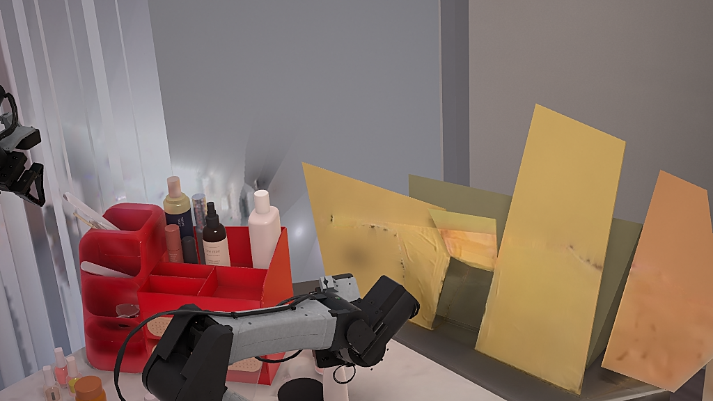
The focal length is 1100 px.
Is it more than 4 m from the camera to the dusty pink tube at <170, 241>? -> no
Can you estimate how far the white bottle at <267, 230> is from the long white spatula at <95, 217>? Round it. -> 0.3 m
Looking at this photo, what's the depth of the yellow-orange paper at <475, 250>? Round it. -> 2.2 m
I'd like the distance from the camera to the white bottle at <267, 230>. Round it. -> 1.9 m
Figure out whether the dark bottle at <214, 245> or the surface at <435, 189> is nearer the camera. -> the dark bottle at <214, 245>
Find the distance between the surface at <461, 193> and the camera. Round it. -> 2.3 m
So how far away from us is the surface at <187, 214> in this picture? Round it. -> 1.9 m
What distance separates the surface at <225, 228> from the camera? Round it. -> 2.0 m
